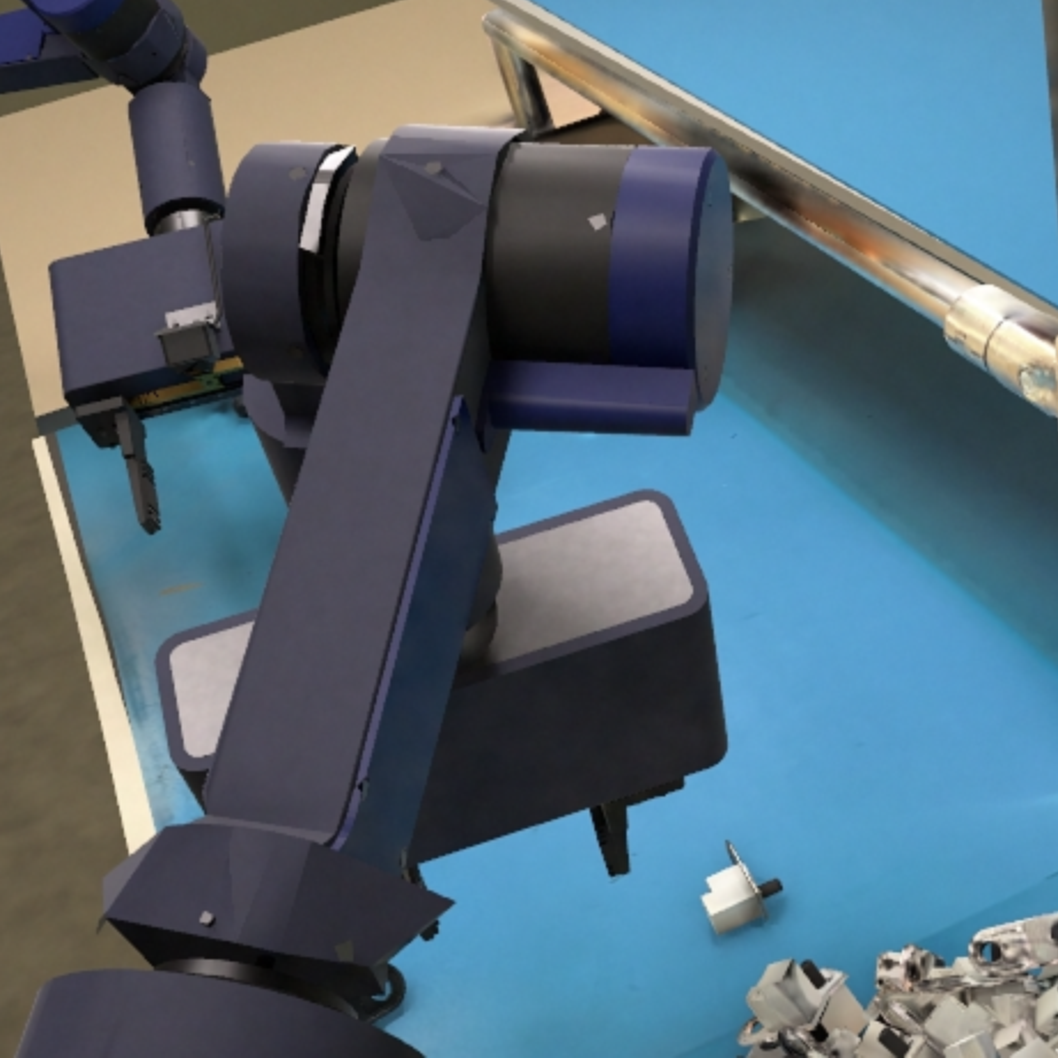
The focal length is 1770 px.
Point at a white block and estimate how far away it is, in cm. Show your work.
Pixel: (774, 1006)
Endpoints: (748, 1002), (828, 1002)
Apparent size = 828 − 748 = 80 px
Real size ≈ 2.9 cm
Distance from the camera = focal length × real size / apparent size = 1770 × 2.9 / 80 = 64.2 cm
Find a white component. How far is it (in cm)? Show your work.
Pixel: (726, 889)
Endpoints: (718, 936), (750, 872)
Apparent size = √((750 − 718)² + (936 − 872)²) = 72 px
Real size ≈ 2.9 cm
Distance from the camera = focal length × real size / apparent size = 1770 × 2.9 / 72 = 71.3 cm
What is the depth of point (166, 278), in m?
0.945
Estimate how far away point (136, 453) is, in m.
0.921
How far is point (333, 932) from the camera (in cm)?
26.8
